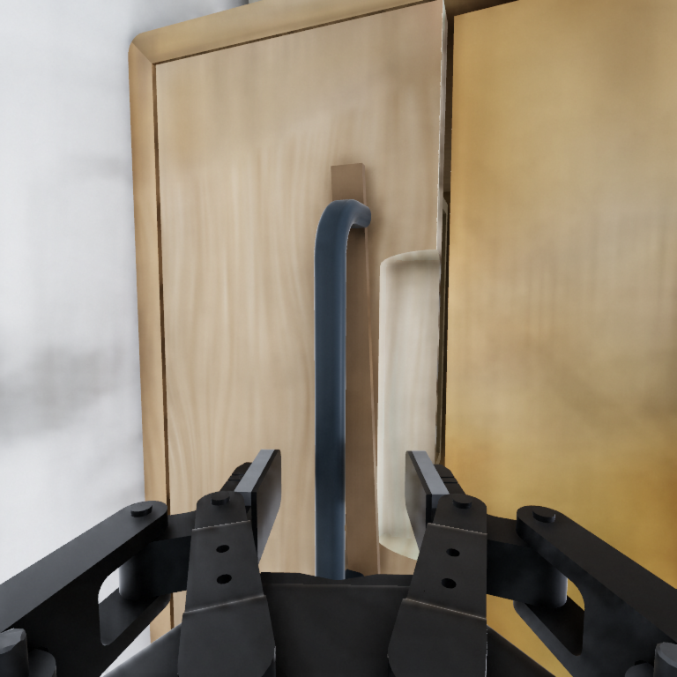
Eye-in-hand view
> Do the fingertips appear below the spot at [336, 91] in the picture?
yes
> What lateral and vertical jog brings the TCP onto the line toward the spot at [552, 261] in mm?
right by 75 / up by 79
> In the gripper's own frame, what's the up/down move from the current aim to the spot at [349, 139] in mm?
up by 131
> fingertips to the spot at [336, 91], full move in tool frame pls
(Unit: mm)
left by 3 / up by 151 / forward by 33
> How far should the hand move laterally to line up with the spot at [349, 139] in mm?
right by 2
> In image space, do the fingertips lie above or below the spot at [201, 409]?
below
